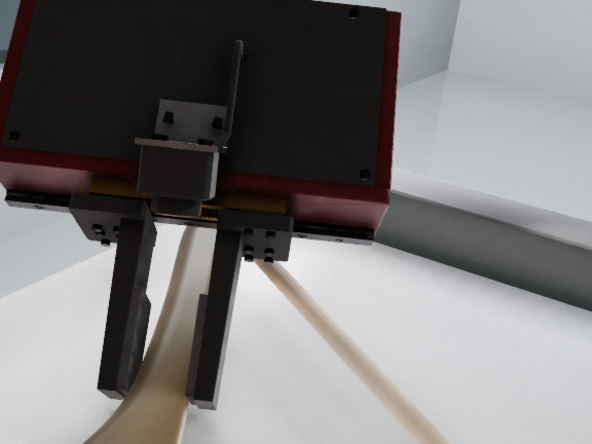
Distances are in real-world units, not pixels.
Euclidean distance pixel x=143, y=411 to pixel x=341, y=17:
17 cm
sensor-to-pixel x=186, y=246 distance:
37 cm
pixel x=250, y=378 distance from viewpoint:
32 cm
